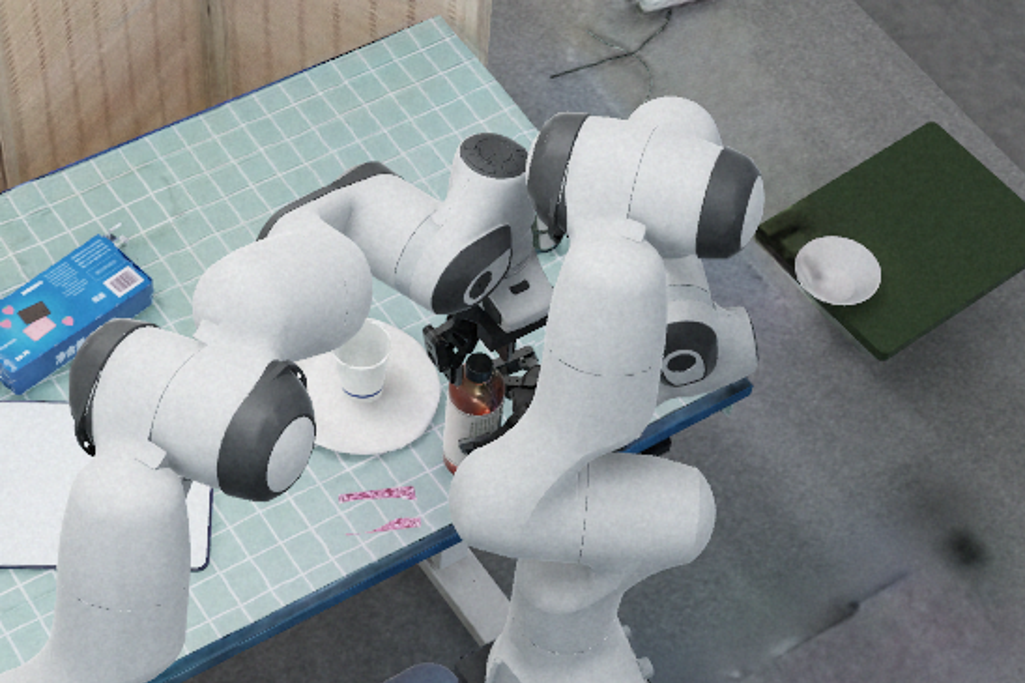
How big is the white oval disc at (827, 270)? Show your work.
Real size ≈ 13.2 cm
Opposite edges: (795, 270), (880, 270)
Size in pixels = 880 - 795 = 85 px
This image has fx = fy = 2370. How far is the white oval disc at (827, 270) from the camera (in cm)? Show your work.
Distance = focal length × real size / size in pixels = 2370 × 13.2 / 85 = 368.0 cm
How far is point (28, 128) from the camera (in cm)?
311.6
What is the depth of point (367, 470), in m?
2.702
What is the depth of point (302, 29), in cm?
333.9
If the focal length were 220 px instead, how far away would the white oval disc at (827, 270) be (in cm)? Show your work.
Distance = focal length × real size / size in pixels = 220 × 13.2 / 85 = 34.2 cm
